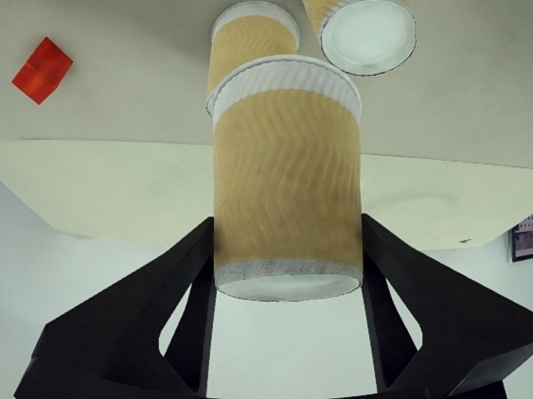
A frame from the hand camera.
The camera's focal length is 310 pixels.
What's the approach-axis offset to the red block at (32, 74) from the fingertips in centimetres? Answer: 12.4 cm
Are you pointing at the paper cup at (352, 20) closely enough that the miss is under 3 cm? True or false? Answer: false
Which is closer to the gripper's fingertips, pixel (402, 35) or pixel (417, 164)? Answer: pixel (402, 35)
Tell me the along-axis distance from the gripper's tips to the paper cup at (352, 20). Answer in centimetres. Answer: 7.1 cm
